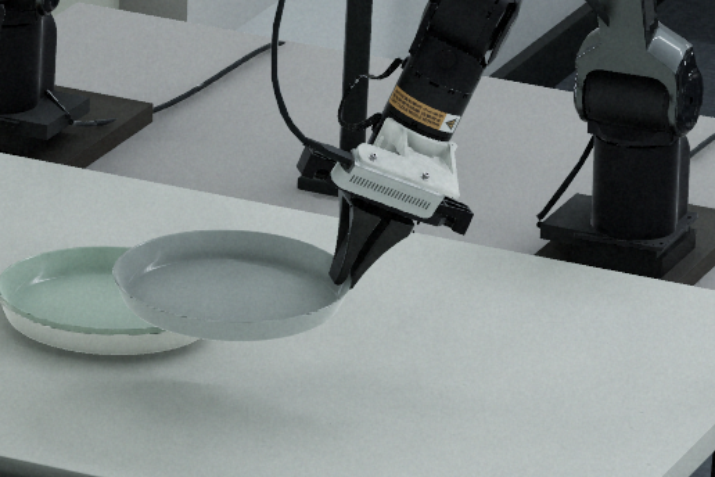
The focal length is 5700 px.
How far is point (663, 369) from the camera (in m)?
4.532
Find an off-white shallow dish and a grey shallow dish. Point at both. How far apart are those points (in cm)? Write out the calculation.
Off-white shallow dish: pixel (60, 339), depth ≈ 448.9 cm
Grey shallow dish: pixel (187, 280), depth ≈ 444.1 cm
Difference across the image ≈ 11.2 cm
Depth difference = 448.9 - 444.1 = 4.8 cm
Straight-line distance = sqrt(difference across the image^2 + depth difference^2) = sqrt(11.2^2 + 4.8^2) = 12.2 cm
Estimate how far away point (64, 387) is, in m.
4.432
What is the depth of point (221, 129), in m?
5.122
